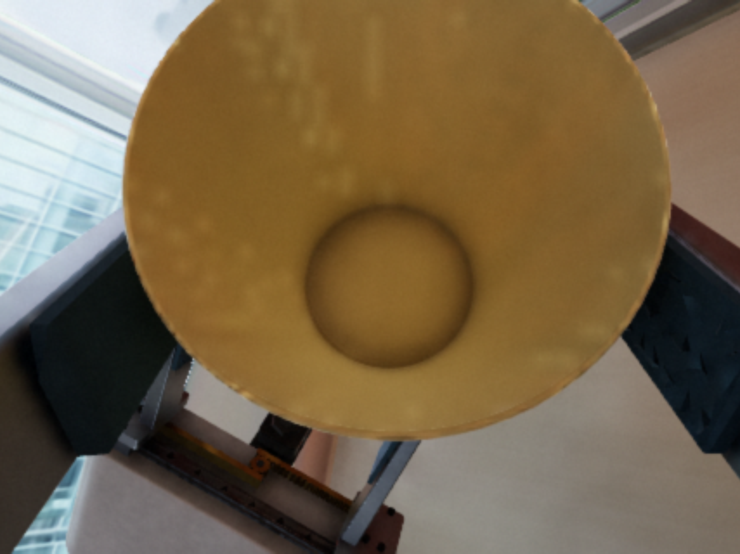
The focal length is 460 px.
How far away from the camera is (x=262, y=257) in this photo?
0.109 metres

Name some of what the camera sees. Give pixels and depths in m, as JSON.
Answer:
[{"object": "yellow plastic cup", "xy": [482, 267], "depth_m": 0.132}]

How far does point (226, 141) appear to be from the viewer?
8.7cm

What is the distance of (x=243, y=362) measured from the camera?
66 mm

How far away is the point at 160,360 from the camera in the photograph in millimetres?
70

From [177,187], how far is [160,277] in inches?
0.76

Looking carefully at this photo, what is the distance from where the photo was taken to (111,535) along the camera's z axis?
23.2 cm

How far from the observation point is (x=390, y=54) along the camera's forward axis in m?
0.092

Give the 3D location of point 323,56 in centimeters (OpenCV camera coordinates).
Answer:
(-0.9, -4.3, 9.0)

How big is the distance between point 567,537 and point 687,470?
12.1cm

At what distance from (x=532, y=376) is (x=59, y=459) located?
0.059m

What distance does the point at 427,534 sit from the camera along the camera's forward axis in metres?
0.525

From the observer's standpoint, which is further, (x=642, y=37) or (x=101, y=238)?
(x=642, y=37)

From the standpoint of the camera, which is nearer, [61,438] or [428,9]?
[61,438]

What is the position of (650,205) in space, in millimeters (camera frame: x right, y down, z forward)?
(39, -10, 63)

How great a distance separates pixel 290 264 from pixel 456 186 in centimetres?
5.1

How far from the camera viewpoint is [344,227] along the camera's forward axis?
0.147 metres

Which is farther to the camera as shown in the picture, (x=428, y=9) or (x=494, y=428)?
(x=494, y=428)
